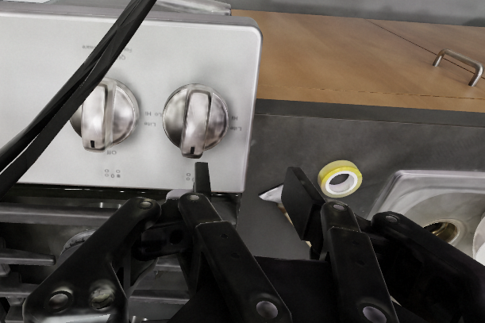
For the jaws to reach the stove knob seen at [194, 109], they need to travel 1 inch left, 1 inch up and 2 inches forward.
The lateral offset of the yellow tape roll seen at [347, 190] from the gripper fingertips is 6 inches right.
